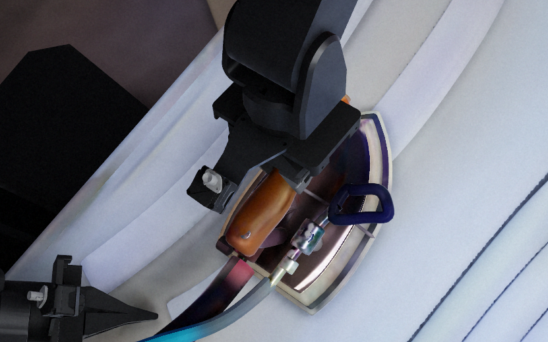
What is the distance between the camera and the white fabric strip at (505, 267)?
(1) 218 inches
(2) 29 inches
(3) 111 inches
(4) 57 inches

(2) 29 inches

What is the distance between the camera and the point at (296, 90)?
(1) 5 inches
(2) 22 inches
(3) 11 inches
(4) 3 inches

(2) 22 inches

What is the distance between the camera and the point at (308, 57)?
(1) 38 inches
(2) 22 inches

(2) 22 inches

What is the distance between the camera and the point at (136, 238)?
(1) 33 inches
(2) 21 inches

(1) 33 inches

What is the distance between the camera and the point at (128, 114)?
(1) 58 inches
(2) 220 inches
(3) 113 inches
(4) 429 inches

(1) 58 inches

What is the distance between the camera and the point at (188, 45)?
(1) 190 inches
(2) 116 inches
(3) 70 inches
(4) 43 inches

(3) 70 inches

